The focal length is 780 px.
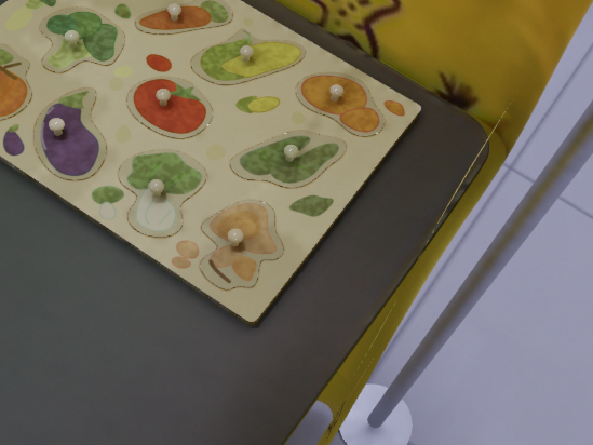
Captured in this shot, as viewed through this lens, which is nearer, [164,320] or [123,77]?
[164,320]

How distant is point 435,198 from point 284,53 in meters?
0.160

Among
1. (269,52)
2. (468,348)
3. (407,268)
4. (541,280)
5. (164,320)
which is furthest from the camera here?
(541,280)

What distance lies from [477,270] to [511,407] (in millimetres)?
573

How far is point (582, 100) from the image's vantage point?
166.5 centimetres

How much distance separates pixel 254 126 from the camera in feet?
1.806

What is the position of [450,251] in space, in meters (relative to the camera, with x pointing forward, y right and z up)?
(1.417, 0.281, -0.052)

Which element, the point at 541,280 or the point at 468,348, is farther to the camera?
the point at 541,280

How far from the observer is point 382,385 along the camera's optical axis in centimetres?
126.2

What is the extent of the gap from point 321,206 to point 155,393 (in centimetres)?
16.5

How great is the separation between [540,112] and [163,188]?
1.292m

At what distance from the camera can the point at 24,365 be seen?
0.445m

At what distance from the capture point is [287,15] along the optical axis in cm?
62.3

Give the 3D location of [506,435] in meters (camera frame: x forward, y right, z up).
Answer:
(1.247, 0.336, -0.342)

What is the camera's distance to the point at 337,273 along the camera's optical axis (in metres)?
0.506

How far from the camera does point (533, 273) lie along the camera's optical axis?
141.6 cm

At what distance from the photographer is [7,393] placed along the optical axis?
1.428 feet
